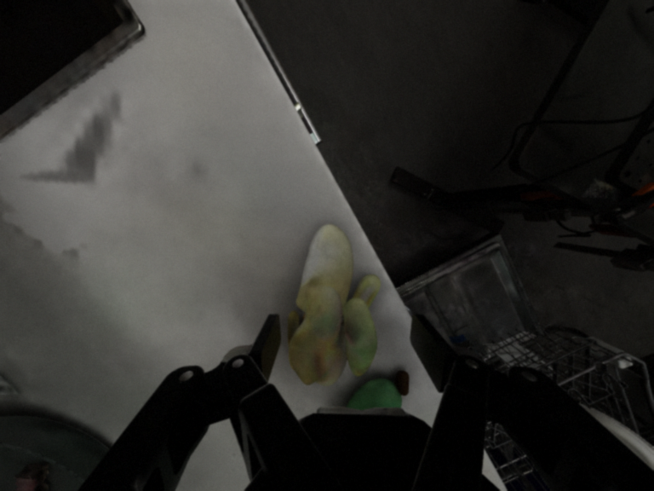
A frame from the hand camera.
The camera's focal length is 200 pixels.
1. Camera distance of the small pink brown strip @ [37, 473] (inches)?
The depth is 9.1 inches.
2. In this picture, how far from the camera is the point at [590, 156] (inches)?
The depth is 12.6 inches.
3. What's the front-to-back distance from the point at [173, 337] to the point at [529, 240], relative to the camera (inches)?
Around 35.0 inches deeper.
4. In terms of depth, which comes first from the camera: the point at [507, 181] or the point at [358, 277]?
The point at [358, 277] is closer.
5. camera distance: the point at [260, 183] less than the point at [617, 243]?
yes
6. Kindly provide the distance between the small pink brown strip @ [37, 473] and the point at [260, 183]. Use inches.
Around 16.5 inches.
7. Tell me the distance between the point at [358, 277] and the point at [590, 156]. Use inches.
17.3 inches or so.
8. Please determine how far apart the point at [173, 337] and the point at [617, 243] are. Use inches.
They're about 78.6 inches apart.
